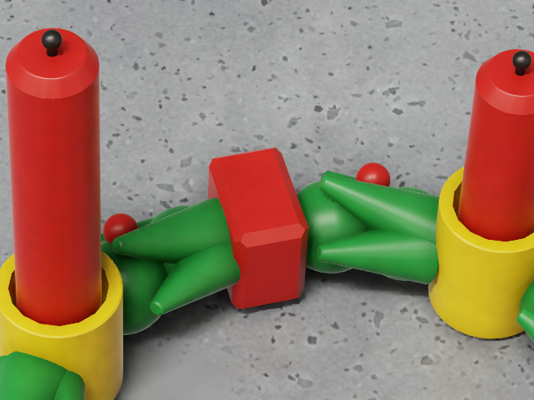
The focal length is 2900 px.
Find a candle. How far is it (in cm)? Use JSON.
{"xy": [62, 213], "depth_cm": 51.7}
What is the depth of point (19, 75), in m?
0.495
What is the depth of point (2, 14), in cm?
63.0
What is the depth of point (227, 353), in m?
0.573
